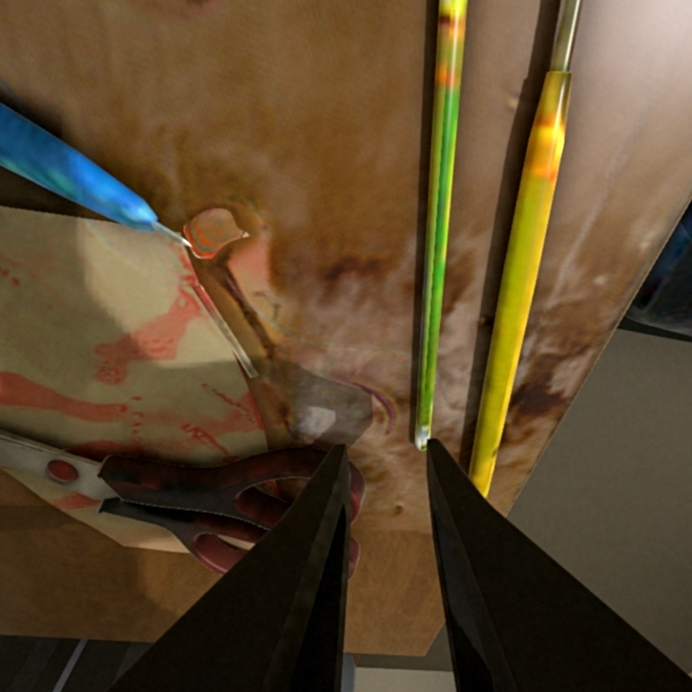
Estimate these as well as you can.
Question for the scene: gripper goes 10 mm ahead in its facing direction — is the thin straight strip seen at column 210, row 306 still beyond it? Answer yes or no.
yes
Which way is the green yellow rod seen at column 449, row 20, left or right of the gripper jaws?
right
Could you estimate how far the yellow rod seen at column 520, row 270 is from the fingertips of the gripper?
about 60 mm
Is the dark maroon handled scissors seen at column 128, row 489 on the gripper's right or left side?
left
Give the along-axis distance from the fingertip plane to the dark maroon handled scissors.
about 17 mm
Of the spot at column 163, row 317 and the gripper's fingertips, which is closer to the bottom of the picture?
the gripper's fingertips
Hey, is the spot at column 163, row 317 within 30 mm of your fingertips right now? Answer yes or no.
no
